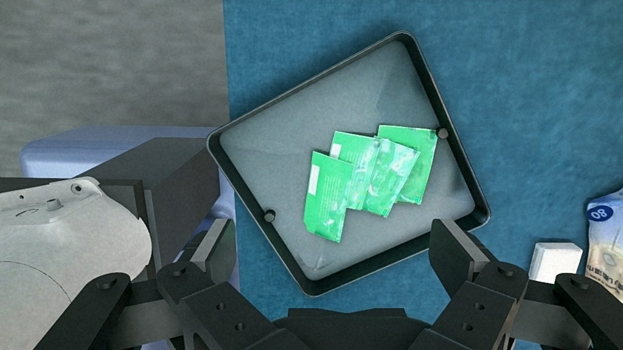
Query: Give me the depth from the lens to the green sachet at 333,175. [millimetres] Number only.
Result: 458
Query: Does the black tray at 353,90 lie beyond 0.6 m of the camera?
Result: No
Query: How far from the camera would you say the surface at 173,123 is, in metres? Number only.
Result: 1.193
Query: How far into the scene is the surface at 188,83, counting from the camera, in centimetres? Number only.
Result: 115.1
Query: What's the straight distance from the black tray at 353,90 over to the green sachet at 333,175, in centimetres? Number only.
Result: 11.0
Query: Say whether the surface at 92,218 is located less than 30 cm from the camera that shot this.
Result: No
